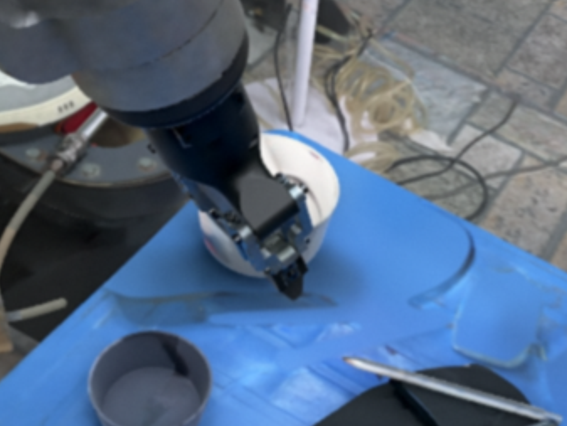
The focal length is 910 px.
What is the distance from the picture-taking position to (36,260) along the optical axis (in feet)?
3.512

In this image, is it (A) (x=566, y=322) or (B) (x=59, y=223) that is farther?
(B) (x=59, y=223)

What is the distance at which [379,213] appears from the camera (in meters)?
0.777

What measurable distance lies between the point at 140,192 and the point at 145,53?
0.586 metres

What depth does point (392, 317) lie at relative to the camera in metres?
0.703

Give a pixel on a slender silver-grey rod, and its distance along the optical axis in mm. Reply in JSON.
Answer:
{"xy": [401, 374], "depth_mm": 628}

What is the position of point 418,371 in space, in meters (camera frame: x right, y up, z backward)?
(0.097, -0.114, -0.646)

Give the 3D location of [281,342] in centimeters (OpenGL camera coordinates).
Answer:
(-0.1, -9.7, -67.8)

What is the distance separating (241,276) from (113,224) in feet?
1.022

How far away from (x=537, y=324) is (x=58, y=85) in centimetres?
51.2

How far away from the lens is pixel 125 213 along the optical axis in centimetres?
93.0

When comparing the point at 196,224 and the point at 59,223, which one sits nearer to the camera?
the point at 196,224

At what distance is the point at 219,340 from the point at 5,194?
433 mm

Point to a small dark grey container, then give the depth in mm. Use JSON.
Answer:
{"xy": [172, 393], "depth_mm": 638}

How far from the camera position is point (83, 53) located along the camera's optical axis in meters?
0.338

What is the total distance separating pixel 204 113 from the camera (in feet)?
1.229

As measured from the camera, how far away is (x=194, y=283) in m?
0.708

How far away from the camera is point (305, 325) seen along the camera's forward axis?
2.264 ft
